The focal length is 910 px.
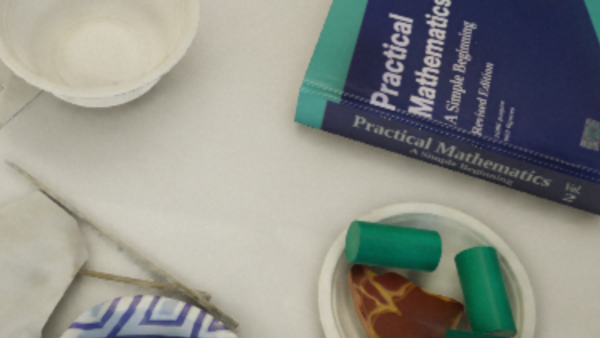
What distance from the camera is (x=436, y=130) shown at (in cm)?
65.6

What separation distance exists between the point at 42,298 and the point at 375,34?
30.9 centimetres

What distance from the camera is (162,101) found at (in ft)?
2.278

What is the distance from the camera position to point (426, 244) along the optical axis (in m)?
0.620

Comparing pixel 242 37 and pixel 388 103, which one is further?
pixel 242 37

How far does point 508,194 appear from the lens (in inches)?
26.94

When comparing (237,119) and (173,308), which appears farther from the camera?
(237,119)

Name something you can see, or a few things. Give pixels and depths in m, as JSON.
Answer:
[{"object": "blue book", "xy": [394, 26], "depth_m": 0.695}, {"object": "white empty bowl", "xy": [130, 31], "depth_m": 0.718}]

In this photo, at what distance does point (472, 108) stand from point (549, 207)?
0.311 feet

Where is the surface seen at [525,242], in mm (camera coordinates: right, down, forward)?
(163, 53, 666)

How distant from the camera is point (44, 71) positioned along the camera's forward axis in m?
0.690

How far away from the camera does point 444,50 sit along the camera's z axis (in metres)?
0.689

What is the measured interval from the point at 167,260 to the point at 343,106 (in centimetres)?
16.7

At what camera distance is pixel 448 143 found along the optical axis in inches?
26.01

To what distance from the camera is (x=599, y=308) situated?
647 mm

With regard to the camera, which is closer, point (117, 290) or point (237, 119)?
point (117, 290)

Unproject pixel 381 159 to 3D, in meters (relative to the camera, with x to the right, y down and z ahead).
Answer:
(0.061, -0.007, 0.688)
